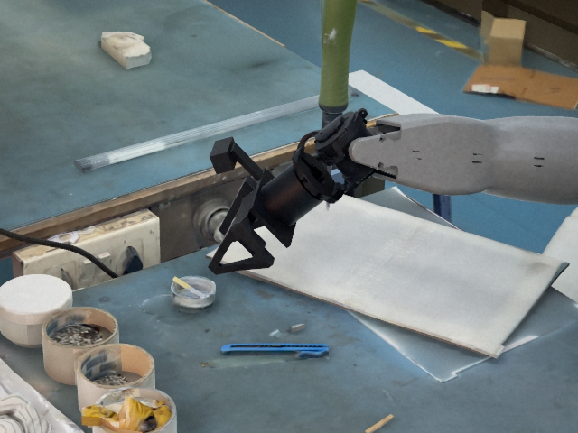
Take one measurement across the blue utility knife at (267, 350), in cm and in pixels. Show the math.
Real size ≈ 12.7 cm
Edge pixels: (220, 350), (328, 350)
Apparent size = 328 - 220 = 108 px
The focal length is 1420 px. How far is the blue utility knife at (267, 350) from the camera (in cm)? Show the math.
Depth = focal length × real size / apparent size = 1420 × 12.7 / 108 = 167.0 cm
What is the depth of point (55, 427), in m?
1.520
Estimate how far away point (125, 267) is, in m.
1.990
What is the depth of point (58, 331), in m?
1.647
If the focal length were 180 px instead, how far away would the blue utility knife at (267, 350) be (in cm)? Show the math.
Depth = focal length × real size / apparent size = 180 × 12.7 / 108 = 21.2 cm
